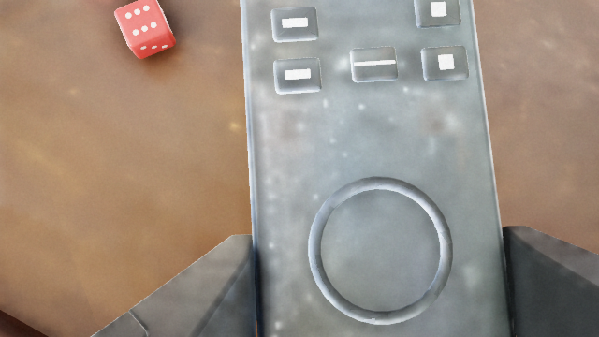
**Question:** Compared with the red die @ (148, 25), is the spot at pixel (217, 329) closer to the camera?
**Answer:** yep

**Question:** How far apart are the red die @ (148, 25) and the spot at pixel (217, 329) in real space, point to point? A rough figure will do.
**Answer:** 14cm

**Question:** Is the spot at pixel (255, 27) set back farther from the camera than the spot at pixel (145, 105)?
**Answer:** nope

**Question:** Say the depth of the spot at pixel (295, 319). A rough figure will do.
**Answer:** 10cm

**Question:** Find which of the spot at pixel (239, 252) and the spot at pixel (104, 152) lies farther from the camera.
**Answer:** the spot at pixel (104, 152)

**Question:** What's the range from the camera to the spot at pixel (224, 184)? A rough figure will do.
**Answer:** 20cm

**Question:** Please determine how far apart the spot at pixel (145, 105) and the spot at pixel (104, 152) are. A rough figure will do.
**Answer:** 2cm

